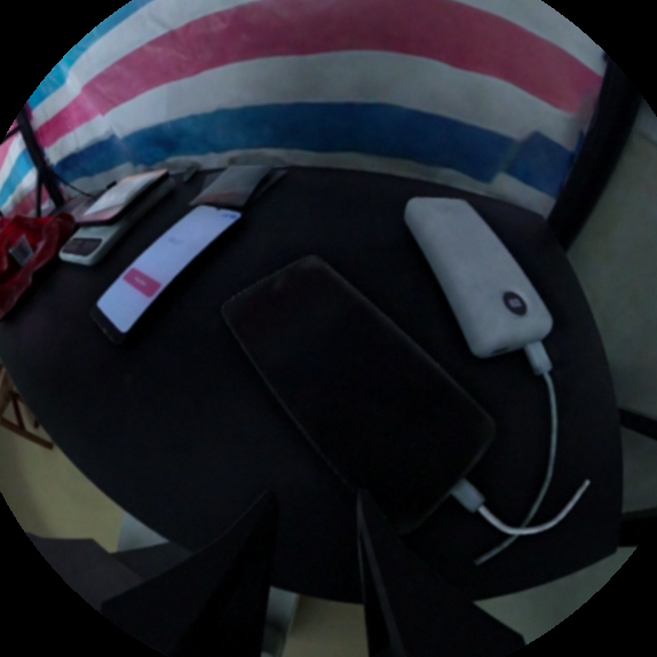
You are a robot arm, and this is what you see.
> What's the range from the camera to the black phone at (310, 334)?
Roughly 147 mm from the viewpoint.
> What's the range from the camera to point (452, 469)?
Roughly 104 mm from the viewpoint.
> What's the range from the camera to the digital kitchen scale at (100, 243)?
Roughly 213 mm from the viewpoint.
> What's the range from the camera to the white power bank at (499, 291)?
Roughly 137 mm from the viewpoint.
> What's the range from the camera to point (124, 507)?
Roughly 97 mm from the viewpoint.
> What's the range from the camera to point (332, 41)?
Roughly 130 mm from the viewpoint.
